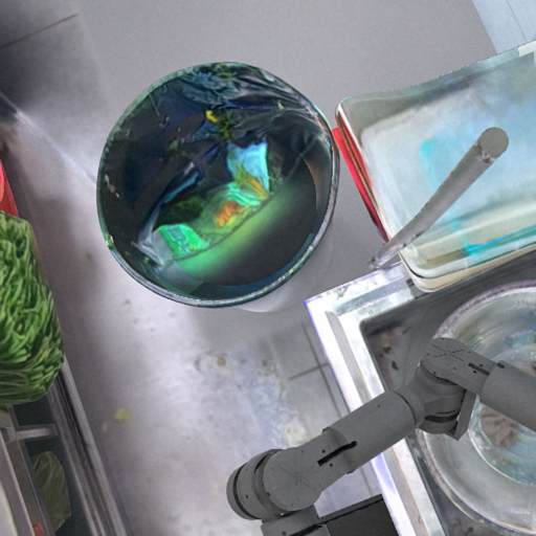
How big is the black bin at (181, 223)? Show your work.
True size ≈ 48.3 cm
Edge pixels: (204, 307), (230, 62)
Apparent size = sqrt((230 - 204)^2 + (307 - 62)^2) = 246 px
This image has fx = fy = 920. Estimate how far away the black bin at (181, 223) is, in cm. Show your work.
Distance = focal length * true size / apparent size = 920 * 48.3 / 246 = 180.6 cm
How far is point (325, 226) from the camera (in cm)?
173.6
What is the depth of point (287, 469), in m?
1.267
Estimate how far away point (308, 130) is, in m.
1.888
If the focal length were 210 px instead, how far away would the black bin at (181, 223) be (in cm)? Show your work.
Distance = focal length * true size / apparent size = 210 * 48.3 / 246 = 41.2 cm
